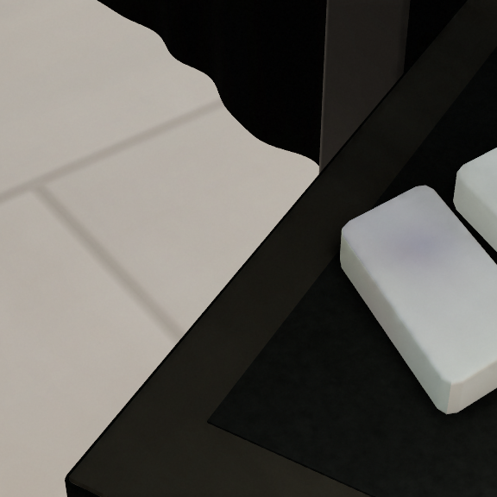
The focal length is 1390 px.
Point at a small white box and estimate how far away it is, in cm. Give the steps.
Position in the image: (393, 259)
Edges: (384, 331), (491, 258)
Span in pixels = √((491 - 384)² + (331 - 258)²) = 130 px
Real span ≈ 3.3 cm
Depth = focal length · real span / span in pixels = 1390 · 3.3 / 130 = 35.3 cm
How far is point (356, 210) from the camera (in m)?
0.379
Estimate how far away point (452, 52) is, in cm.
43.5
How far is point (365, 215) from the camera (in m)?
0.359
